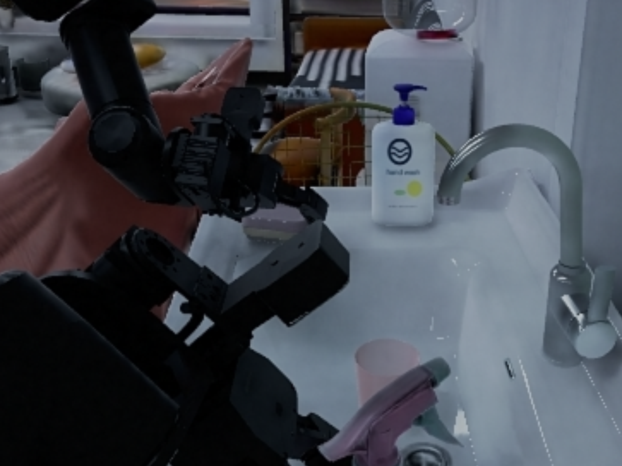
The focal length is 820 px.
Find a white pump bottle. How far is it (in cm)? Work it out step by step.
Position in the image: (413, 158)
Opposite edges: (403, 125), (403, 226)
Apparent span = 226 - 125 = 101 px
True span ≈ 15.4 cm
Distance from the camera = focal length · true span / apparent span = 820 · 15.4 / 101 = 125.0 cm
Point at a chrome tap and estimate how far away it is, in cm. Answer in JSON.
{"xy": [556, 345], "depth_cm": 89.2}
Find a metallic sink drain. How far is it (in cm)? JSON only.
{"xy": [427, 456], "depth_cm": 96.0}
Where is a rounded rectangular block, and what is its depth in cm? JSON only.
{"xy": [261, 233], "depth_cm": 117.6}
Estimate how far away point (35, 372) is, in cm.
36.5
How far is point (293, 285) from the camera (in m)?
0.46
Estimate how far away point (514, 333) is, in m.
0.97
